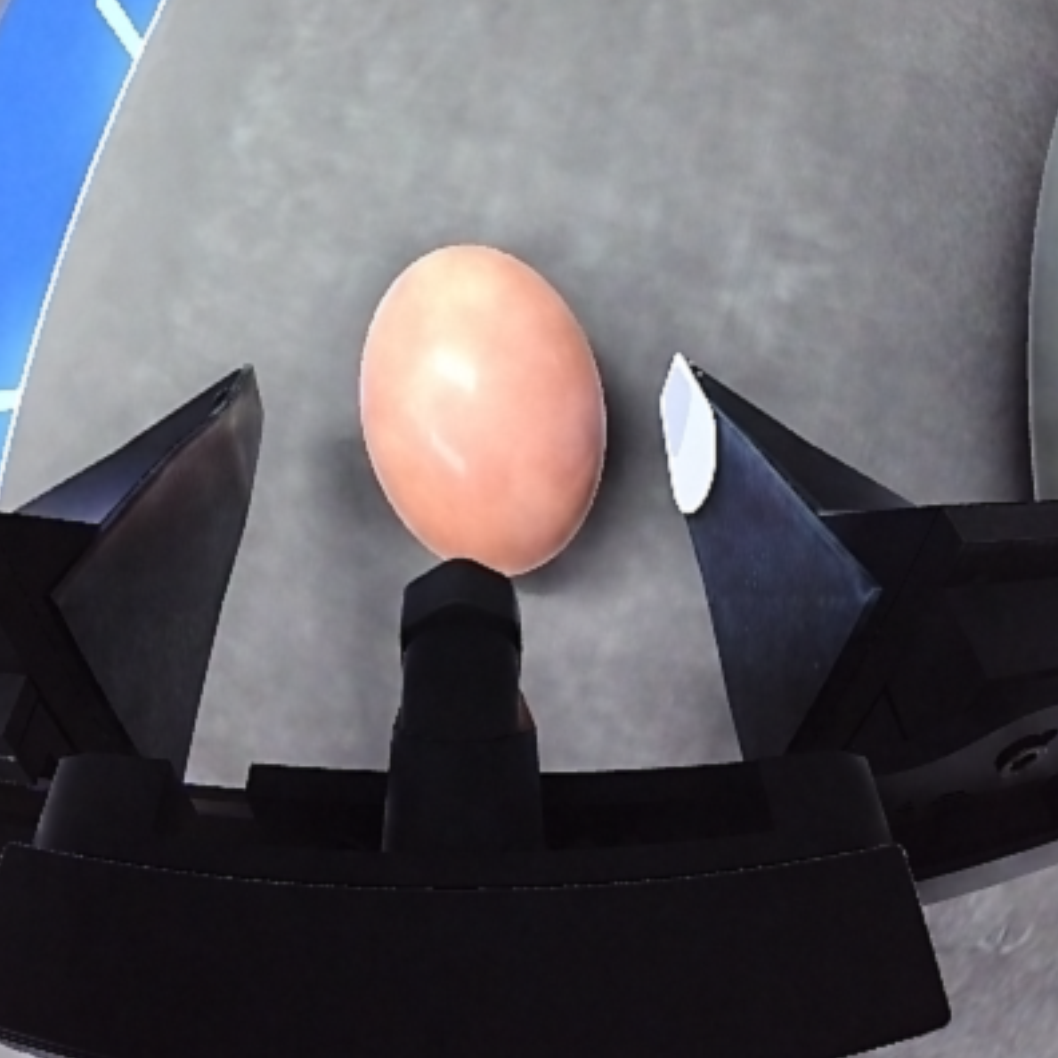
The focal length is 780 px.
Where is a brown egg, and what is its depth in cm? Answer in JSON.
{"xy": [500, 364], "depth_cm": 11.6}
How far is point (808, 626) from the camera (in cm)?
8.3
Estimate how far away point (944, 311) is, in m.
0.15
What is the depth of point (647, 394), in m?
0.16
